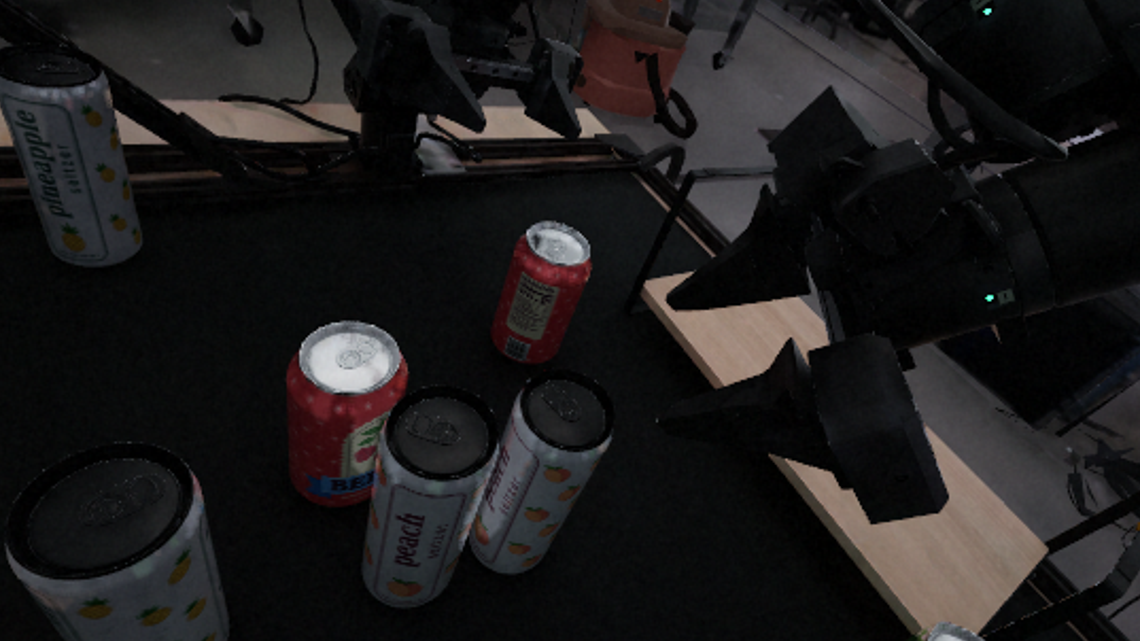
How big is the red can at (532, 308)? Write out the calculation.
True span: about 13.0 cm
Edges: (512, 360), (566, 225)
Apparent span = sqrt((566 - 512)^2 + (360 - 225)^2) = 145 px
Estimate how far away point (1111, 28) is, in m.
0.202
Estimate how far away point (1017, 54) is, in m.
0.216
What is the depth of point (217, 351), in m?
0.453
